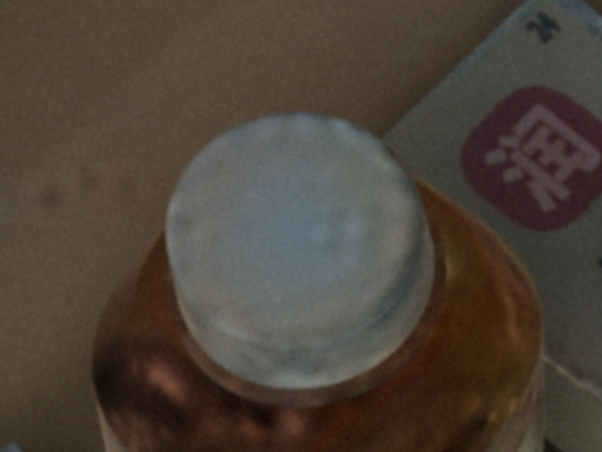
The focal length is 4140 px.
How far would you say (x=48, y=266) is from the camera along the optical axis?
30.96 inches

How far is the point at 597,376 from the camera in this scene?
72.8 centimetres

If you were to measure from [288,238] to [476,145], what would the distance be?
0.123 metres

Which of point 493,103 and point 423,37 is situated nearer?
point 493,103

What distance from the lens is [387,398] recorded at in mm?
647

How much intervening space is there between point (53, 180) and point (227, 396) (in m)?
0.154

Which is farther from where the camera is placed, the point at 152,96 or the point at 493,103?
the point at 152,96

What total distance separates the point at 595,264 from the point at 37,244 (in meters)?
0.115

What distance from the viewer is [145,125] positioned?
79.7cm

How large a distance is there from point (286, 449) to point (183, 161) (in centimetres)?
15.5

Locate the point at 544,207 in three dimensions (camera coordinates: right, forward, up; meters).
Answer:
(0.044, 0.741, 0.003)

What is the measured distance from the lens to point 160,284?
658 mm

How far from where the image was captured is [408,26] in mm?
803

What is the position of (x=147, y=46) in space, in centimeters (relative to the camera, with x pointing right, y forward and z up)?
(-3.0, 80.4, 3.5)

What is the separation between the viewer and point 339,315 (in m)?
0.625

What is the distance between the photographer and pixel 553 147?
74.6 centimetres

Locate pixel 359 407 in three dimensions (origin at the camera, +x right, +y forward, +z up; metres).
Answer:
(0.009, 0.646, -0.028)

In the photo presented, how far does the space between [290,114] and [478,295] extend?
0.045m

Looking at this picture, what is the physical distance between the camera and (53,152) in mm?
796

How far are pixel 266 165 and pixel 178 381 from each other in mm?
41
